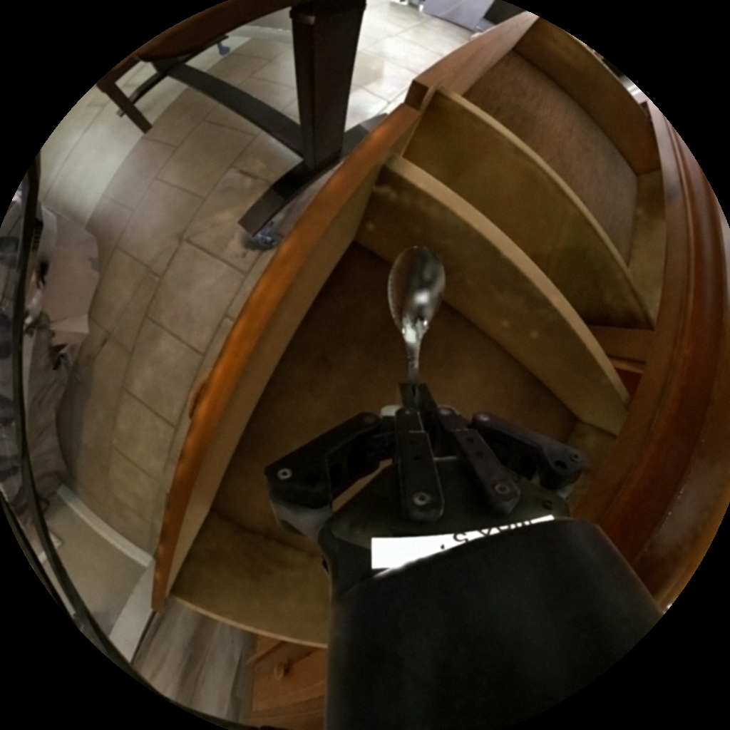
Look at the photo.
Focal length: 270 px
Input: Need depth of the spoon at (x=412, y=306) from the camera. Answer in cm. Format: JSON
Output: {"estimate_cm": 15.6}
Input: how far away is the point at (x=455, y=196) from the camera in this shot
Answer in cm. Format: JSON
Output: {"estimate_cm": 10.5}
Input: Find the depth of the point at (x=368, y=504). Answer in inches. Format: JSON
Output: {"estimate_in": 2.8}
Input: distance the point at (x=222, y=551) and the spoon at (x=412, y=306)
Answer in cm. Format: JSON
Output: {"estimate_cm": 28.2}
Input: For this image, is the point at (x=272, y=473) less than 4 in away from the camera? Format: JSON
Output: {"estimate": true}
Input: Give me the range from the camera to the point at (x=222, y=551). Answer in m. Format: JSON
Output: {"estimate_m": 0.196}
